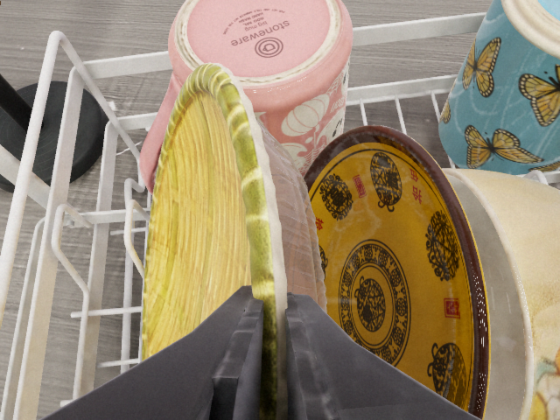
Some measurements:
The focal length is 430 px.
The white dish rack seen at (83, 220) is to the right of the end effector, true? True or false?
False

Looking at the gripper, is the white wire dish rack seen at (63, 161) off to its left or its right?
Left

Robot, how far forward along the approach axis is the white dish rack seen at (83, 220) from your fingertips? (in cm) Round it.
12 centimeters

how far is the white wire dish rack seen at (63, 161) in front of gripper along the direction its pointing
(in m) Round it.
0.14 meters

